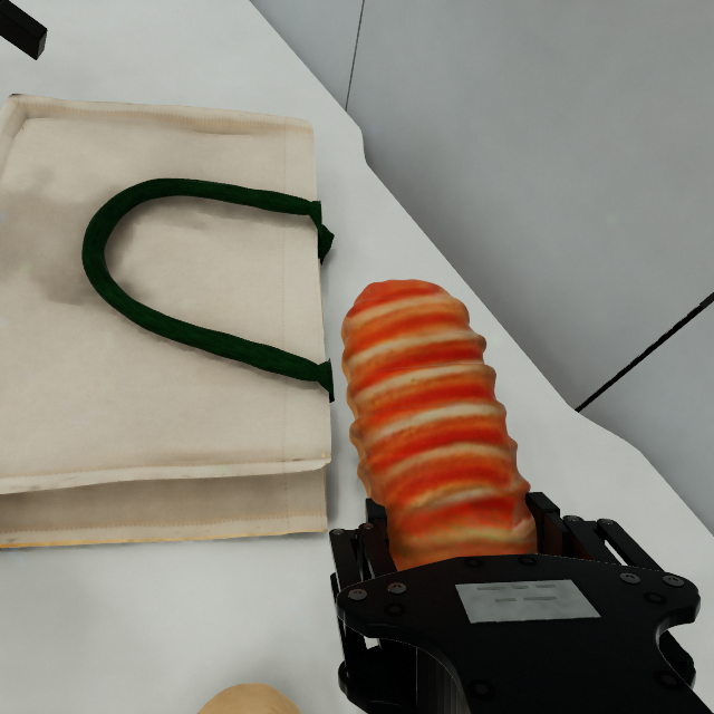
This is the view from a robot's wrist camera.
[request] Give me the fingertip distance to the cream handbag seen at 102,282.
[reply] 254 mm
